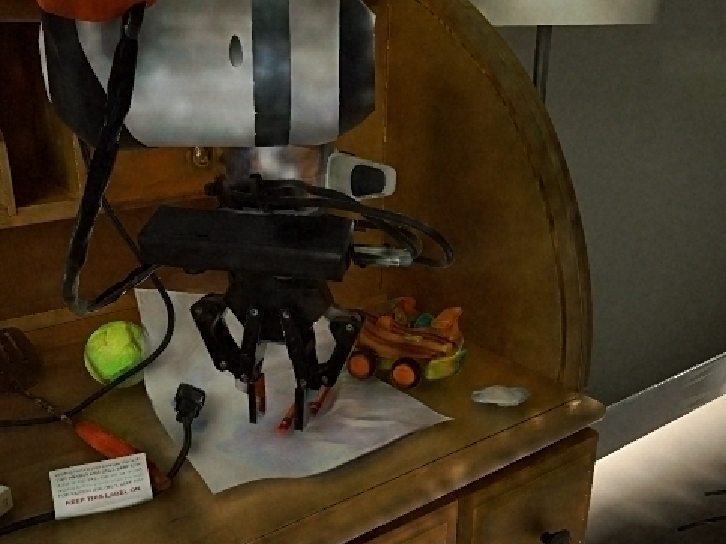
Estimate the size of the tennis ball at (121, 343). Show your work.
Actual size: about 5.8 cm
Endpoints: (87, 366), (142, 330)
Apparent size = sqrt((142 - 87)^2 + (366 - 330)^2) = 66 px
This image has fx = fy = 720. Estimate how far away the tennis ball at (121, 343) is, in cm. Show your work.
Distance = focal length * actual size / apparent size = 720 * 5.8 / 66 = 63.3 cm
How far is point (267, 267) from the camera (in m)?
0.44
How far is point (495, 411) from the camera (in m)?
0.63
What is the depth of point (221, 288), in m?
0.88
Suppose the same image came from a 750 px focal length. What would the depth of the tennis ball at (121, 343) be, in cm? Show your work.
Distance = focal length * actual size / apparent size = 750 * 5.8 / 66 = 65.9 cm
